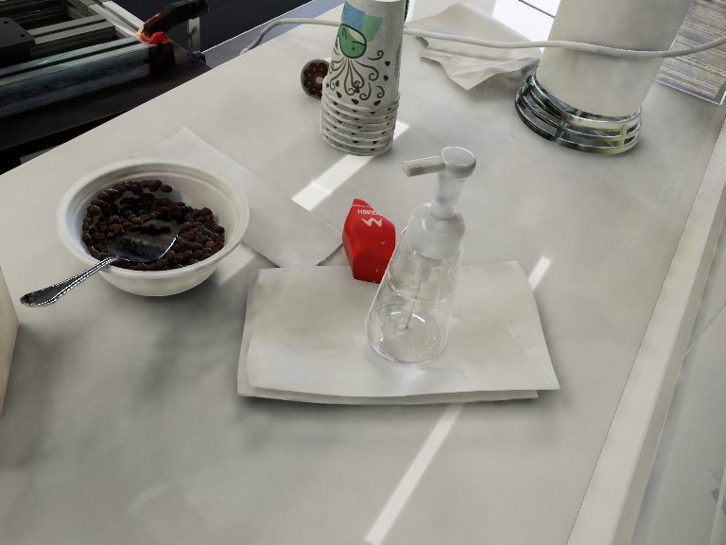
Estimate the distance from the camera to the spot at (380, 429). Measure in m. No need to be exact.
0.50 m
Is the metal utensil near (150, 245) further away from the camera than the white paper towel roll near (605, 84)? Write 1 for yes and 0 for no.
0
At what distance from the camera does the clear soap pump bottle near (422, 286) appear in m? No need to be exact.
0.49 m
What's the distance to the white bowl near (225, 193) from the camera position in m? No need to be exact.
0.59 m
